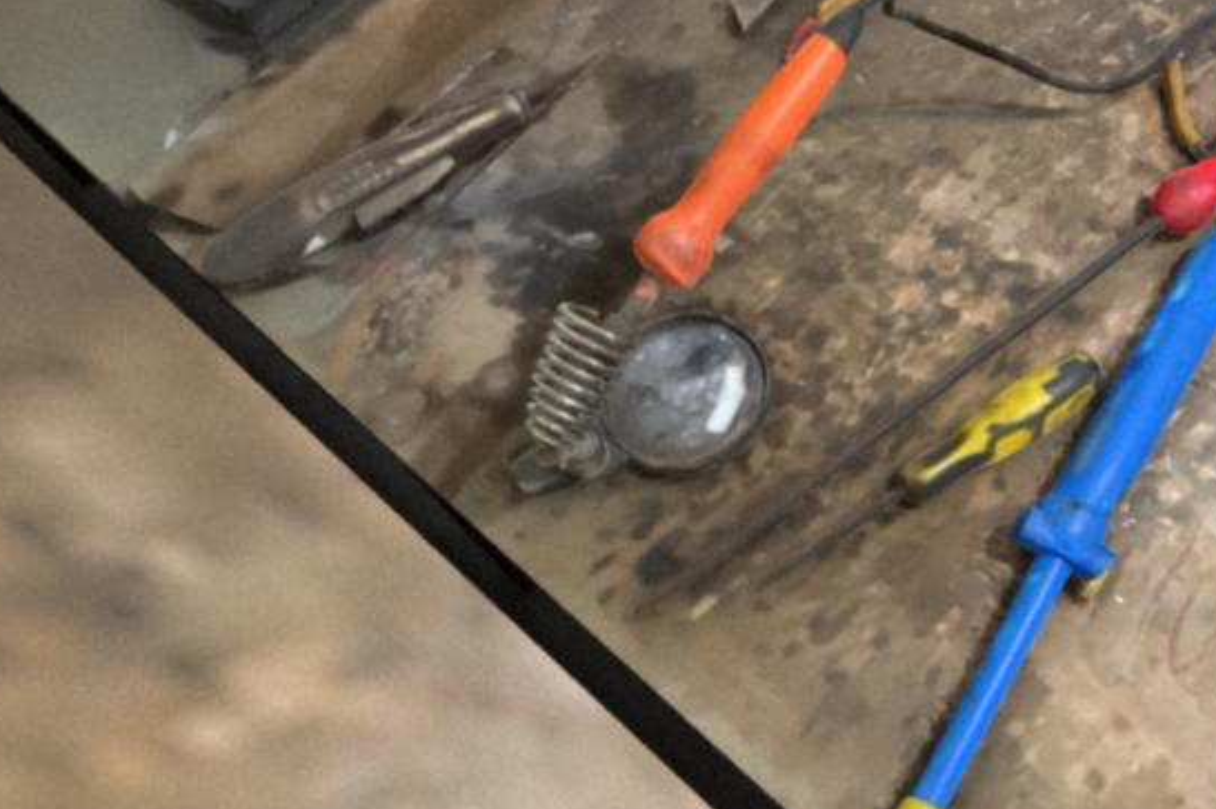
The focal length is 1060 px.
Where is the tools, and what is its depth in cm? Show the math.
Position in the image: (332, 198)
Edge pixels: (203, 268), (529, 106)
Apparent size = sqrt((529 - 203)^2 + (268 - 106)^2) = 364 px
True size ≈ 18.4 cm
Depth = focal length * true size / apparent size = 1060 * 18.4 / 364 = 53.6 cm
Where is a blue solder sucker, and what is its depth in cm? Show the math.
Position in the image: (1199, 298)
Edge pixels: (1015, 518), (1109, 565)
Apparent size = sqrt((1109 - 1015)^2 + (565 - 518)^2) = 105 px
True size ≈ 4.1 cm
Depth = focal length * true size / apparent size = 1060 * 4.1 / 105 = 41.4 cm
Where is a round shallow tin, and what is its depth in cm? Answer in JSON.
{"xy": [714, 394], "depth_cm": 47.6}
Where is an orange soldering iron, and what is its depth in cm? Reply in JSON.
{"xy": [816, 67], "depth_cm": 39.1}
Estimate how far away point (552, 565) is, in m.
0.470
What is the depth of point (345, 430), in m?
1.369
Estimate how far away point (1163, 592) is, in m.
0.443
